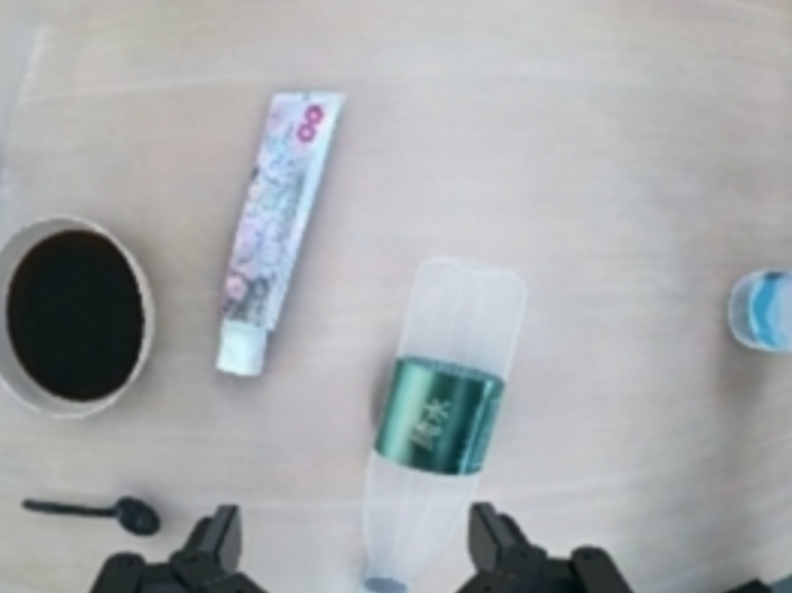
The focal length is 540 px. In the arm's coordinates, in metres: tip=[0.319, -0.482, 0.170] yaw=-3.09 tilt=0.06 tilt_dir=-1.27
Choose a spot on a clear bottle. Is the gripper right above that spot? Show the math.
Clear bottle: pixel (406, 534)
Going straight down, the gripper lands at: (352, 431)
Gap right in the picture: about 0.030 m
Gap up in the picture: about -0.044 m
Picture right, in the arm's axes = (cos(yaw), sin(yaw)) = (cos(-3.09), sin(-3.09)) = (-0.999, -0.052)
Picture up, in the arm's axes = (-sin(yaw), cos(yaw)) = (0.052, -0.999)
Move = gap right * picture right + gap up * picture up = 0.030 * (-0.999, -0.052) + (-0.044) * (0.052, -0.999) = (-0.032, 0.042) m
New position = tip + move = (0.319, -0.482) + (-0.032, 0.042) = (0.287, -0.440) m
Distance to move = sqrt((-0.032)^2 + 0.042^2) = 0.053 m
Lined up (within 0.02 m)? 0.053 >= 0.02, so no
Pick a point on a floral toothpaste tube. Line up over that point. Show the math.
Floral toothpaste tube: pixel (288, 170)
Going straight down, the gripper lands at: (352, 431)
Gap right in the picture: about -0.039 m
Gap up in the picture: about 0.161 m
Picture right, in the arm's axes = (cos(yaw), sin(yaw)) = (cos(-3.09), sin(-3.09)) = (-0.999, -0.052)
Picture up, in the arm's axes = (-sin(yaw), cos(yaw)) = (0.052, -0.999)
Move = gap right * picture right + gap up * picture up = -0.039 * (-0.999, -0.052) + 0.161 * (0.052, -0.999) = (0.047, -0.159) m
New position = tip + move = (0.319, -0.482) + (0.047, -0.159) = (0.366, -0.641) m
Distance to move = sqrt(0.047^2 + (-0.159)^2) = 0.166 m
Lined up before moving (within 0.02 m)? 0.166 >= 0.02, so no
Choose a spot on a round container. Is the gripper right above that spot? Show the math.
Round container: pixel (61, 276)
Going straight down, the gripper lands at: (352, 431)
Gap right in the picture: about -0.178 m
Gap up in the picture: about 0.095 m
Picture right, in the arm's axes = (cos(yaw), sin(yaw)) = (cos(-3.09), sin(-3.09)) = (-0.999, -0.052)
Picture up, in the arm's axes = (-sin(yaw), cos(yaw)) = (0.052, -0.999)
Move = gap right * picture right + gap up * picture up = -0.178 * (-0.999, -0.052) + 0.095 * (0.052, -0.999) = (0.183, -0.086) m
New position = tip + move = (0.319, -0.482) + (0.183, -0.086) = (0.502, -0.568) m
Distance to move = sqrt(0.183^2 + (-0.086)^2) = 0.202 m
Lined up (within 0.02 m)? 0.202 >= 0.02, so no
